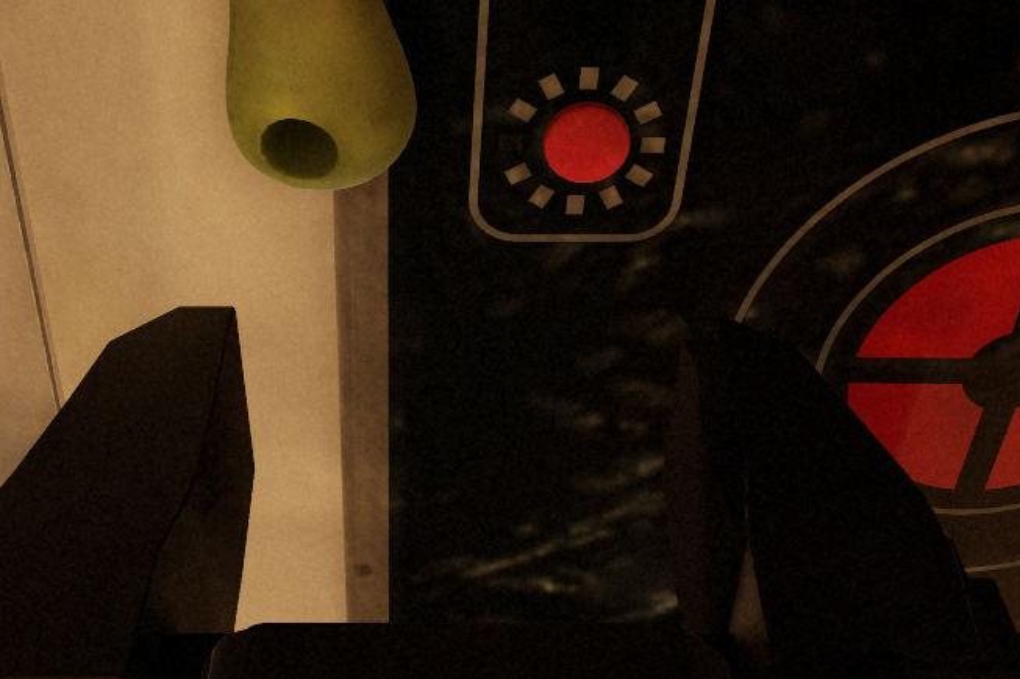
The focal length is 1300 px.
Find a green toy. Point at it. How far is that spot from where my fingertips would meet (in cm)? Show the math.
Where the fingertips would meet: at (454, 376), depth ≈ 14.0 cm
Green toy: at (313, 86), depth ≈ 14.5 cm
Ahead = object depth - fingertip depth = 14.5 - 14.0 = 0.5 cm
Right of the fingertips ≈ -1.6 cm
Down from the fingertips ≈ -3.2 cm
Straight-line distance = √(ahead² + right² + down²) = √(0.5² + (-1.6)² + (-3.2)²) = 3.6 cm
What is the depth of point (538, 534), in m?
0.218
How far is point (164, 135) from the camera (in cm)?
17.6
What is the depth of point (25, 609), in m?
0.098
